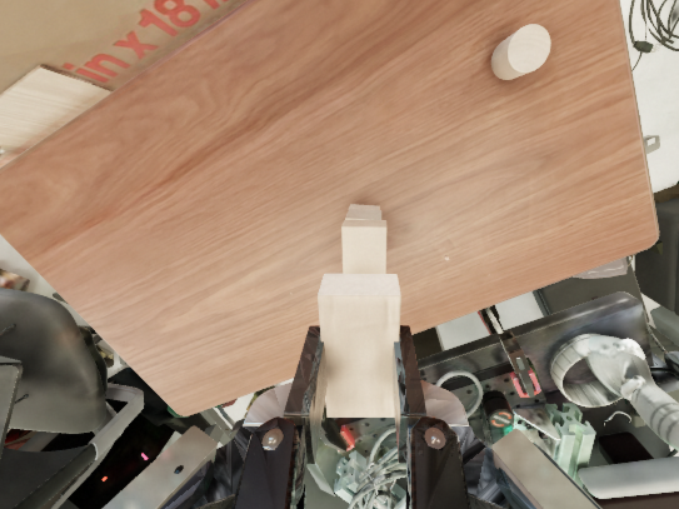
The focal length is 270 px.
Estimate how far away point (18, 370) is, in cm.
53.4
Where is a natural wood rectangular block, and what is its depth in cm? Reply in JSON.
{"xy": [360, 325], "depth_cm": 9.6}
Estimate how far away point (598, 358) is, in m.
0.31
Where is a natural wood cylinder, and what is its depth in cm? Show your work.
Location: (533, 55)
Opposite edges: (510, 36), (533, 71)
Apparent size = sqrt((533 - 510)^2 + (71 - 36)^2) = 42 px
Actual size: about 2.8 cm
Distance = focal length * actual size / apparent size = 270 * 2.8 / 42 = 18.0 cm
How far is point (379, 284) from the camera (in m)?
0.10
